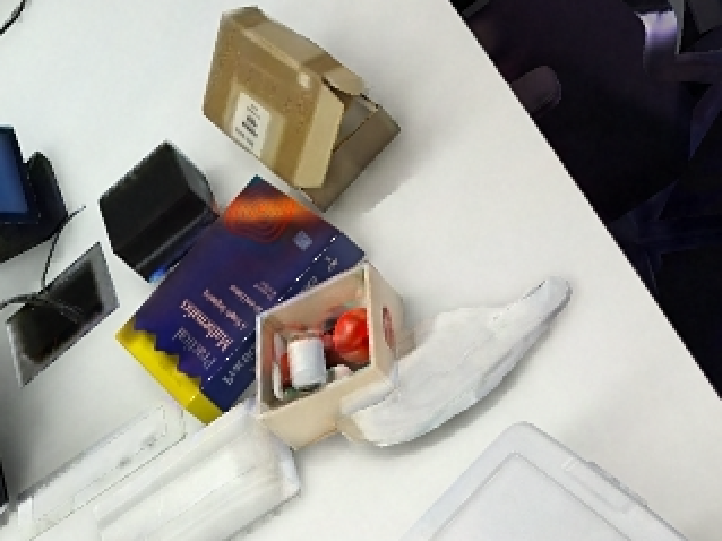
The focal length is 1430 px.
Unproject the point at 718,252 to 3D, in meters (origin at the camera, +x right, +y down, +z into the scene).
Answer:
(0.525, -0.023, 2.222)

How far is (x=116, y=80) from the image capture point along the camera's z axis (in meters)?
1.998

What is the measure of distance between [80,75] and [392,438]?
99.8 centimetres

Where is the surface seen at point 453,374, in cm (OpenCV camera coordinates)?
(8.1, 9.2, 127.8)

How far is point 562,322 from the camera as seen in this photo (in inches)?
50.21

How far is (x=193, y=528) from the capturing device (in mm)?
1344

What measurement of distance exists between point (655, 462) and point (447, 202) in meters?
0.408

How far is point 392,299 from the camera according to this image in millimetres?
1384

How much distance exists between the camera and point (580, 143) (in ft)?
5.959

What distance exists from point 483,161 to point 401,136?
12.9 centimetres

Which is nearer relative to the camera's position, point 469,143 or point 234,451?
point 234,451

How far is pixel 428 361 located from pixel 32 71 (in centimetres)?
110.1

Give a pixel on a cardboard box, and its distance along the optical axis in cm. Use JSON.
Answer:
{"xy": [302, 100], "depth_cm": 152.4}

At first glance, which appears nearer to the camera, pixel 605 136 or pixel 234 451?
pixel 234 451

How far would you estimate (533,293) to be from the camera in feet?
4.254

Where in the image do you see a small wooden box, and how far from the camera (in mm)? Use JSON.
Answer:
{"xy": [370, 379], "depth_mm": 1294}

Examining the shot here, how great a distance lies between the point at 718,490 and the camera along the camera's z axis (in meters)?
1.093

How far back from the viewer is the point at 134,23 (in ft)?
6.761

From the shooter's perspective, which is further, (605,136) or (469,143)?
(605,136)
